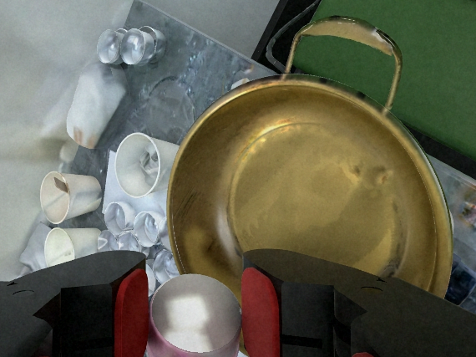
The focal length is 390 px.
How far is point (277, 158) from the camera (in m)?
0.311
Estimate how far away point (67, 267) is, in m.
0.150
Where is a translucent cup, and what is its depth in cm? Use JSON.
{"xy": [114, 215], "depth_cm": 52.6}
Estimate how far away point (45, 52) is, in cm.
48.8
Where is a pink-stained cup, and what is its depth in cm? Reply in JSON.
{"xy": [203, 352], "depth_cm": 14.9}
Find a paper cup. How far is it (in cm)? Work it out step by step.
Pixel: (150, 163)
Edges: (133, 198), (151, 137)
Span in pixels = sqrt((151 - 133)**2 + (198 - 137)**2) = 64 px
Actual span ~ 6.9 cm
Depth = focal length * actual span / span in pixels = 390 * 6.9 / 64 = 42.0 cm
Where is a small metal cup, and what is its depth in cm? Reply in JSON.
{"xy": [139, 43], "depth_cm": 47.5}
